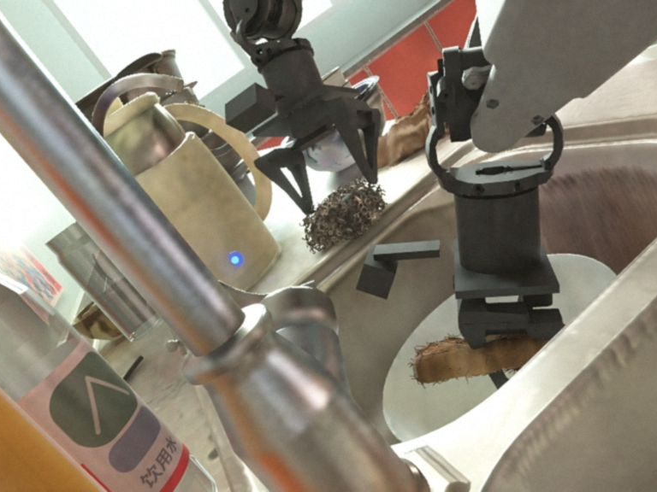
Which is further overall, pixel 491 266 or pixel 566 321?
pixel 566 321

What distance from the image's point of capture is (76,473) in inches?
7.05

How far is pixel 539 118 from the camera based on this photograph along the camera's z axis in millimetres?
343

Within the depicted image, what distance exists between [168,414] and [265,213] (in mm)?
319

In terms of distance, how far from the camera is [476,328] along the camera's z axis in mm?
393

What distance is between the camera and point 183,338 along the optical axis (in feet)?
0.694

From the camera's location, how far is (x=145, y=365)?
657 millimetres

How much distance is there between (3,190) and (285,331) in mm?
1203

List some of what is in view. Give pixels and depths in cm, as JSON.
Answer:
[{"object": "brown sponge", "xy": [477, 361], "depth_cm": 40.1}, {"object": "steel wool scrubber", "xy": [349, 219], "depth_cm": 56.1}]

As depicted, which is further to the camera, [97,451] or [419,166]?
[419,166]

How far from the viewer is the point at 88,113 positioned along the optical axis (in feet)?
2.627

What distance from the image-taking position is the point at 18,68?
18.2cm

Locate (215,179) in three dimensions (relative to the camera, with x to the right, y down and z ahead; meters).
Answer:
(-0.127, -0.075, 0.659)

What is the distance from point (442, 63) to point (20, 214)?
1106 mm

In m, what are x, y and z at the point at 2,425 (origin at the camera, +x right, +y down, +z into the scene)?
(-0.090, 0.050, 0.163)

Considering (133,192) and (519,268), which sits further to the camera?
(519,268)

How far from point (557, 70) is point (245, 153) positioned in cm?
49.1

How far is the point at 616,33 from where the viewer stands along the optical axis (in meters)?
0.295
